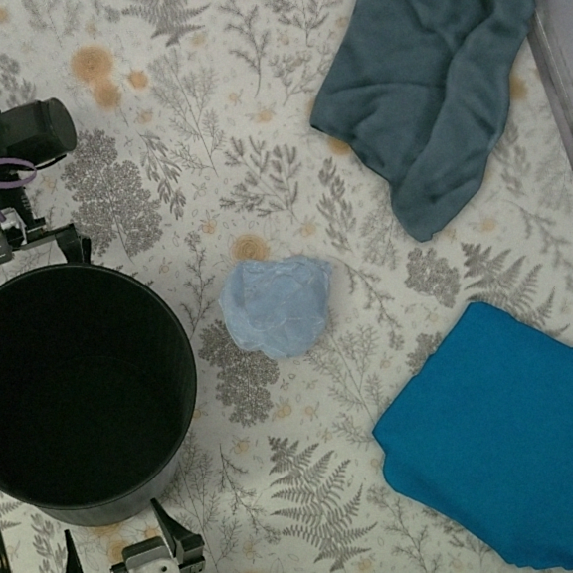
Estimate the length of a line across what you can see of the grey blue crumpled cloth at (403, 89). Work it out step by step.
True span ~ 20.4 cm
Opposite edges: (333, 60), (504, 132)
Span in the image = sqrt((504 - 333)**2 + (132 - 60)**2) = 186 px
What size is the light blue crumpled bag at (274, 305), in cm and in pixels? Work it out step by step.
True span ~ 12.0 cm
Opposite edges: (218, 299), (328, 311)
Span in the image = sqrt((328 - 218)**2 + (311 - 299)**2) = 111 px
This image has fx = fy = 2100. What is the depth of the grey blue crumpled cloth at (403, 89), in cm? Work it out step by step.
Depth = focal length * true span / span in the image = 2100 * 20.4 / 186 = 230.3 cm
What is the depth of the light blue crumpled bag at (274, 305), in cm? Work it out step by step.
Depth = focal length * true span / span in the image = 2100 * 12.0 / 111 = 227.0 cm
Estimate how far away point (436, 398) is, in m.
2.208
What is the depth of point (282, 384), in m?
2.231
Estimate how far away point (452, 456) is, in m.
2.190
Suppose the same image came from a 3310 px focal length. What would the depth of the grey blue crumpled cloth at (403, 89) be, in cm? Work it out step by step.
Depth = focal length * true span / span in the image = 3310 * 20.4 / 186 = 363.0 cm
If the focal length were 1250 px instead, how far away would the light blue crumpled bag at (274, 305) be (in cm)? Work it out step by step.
Depth = focal length * true span / span in the image = 1250 * 12.0 / 111 = 135.1 cm
